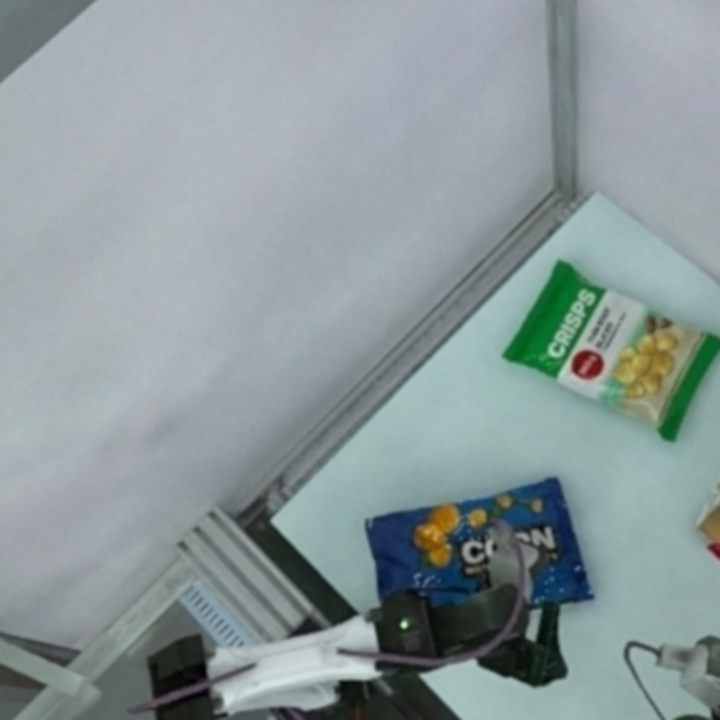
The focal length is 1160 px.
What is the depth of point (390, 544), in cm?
156.9
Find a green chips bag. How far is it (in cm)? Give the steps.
Location: (621, 363)
Opposite edges: (532, 307), (696, 391)
Apparent span = √((696 - 532)² + (391 - 307)²) = 184 px
Real span ≈ 26.4 cm
Depth = focal length · real span / apparent span = 1160 · 26.4 / 184 = 166.4 cm
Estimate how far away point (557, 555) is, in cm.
157.0
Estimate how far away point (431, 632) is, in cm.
128.9
